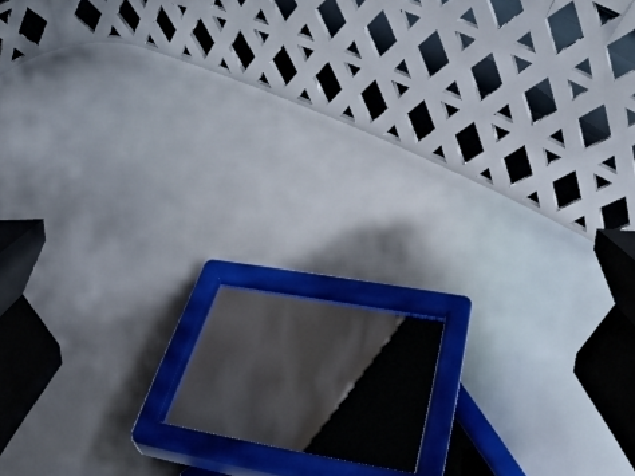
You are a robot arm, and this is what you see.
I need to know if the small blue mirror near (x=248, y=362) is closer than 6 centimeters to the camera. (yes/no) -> no
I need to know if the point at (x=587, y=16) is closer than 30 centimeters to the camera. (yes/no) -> yes
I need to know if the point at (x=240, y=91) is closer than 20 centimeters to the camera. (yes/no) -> yes
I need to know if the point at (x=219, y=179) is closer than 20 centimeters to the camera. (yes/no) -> yes
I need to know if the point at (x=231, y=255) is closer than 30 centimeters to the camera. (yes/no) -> yes
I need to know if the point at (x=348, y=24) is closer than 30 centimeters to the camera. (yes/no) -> yes
